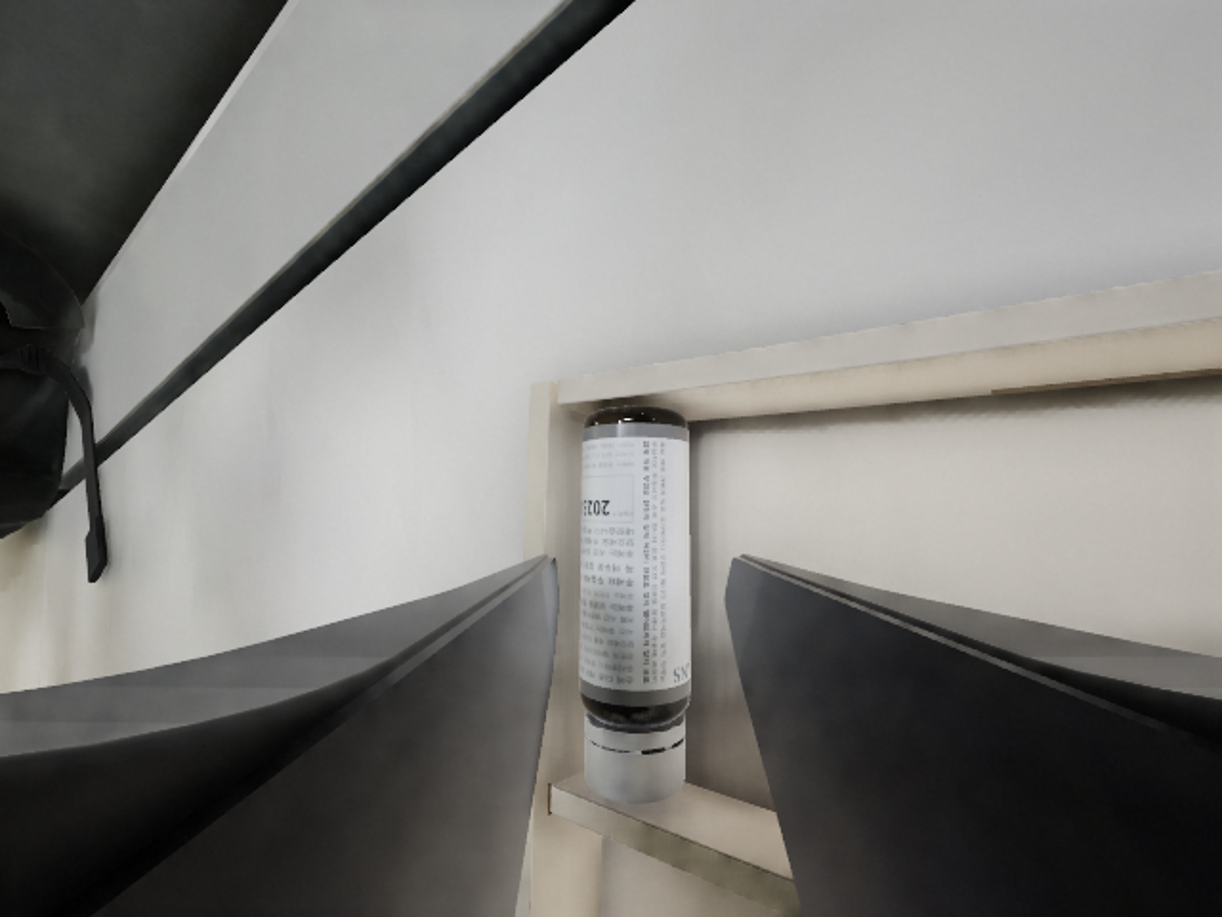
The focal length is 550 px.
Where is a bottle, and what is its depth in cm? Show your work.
Location: (650, 518)
Edges: (634, 405), (634, 727)
Apparent size = 727 - 405 = 322 px
Physical size: about 6.3 cm
Distance from the camera = focal length * physical size / apparent size = 550 * 6.3 / 322 = 10.8 cm
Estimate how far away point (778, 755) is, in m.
0.069
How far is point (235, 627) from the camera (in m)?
0.260
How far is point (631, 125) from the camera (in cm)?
14.8
